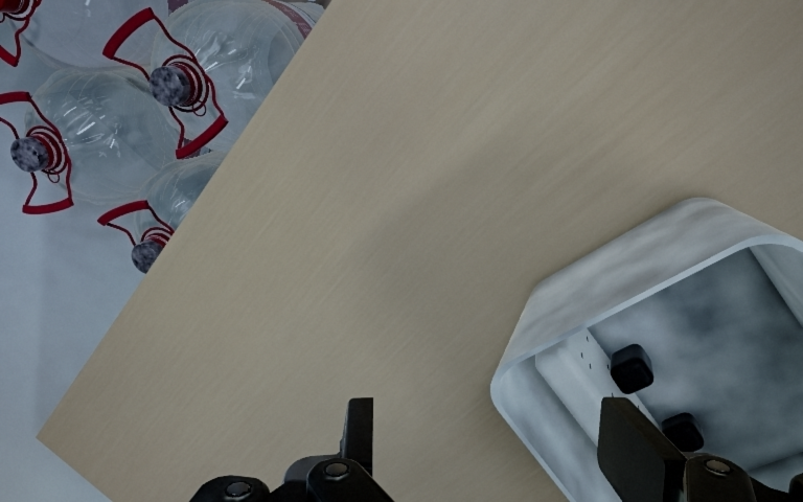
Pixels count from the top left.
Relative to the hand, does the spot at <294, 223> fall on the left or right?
left
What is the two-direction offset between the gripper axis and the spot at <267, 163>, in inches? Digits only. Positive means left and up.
5.6, 3.0
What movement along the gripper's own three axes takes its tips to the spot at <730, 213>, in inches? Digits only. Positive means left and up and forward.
-8.2, 1.6, 8.6
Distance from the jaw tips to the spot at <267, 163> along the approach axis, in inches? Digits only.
15.9
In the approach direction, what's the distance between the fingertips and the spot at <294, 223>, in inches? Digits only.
16.2
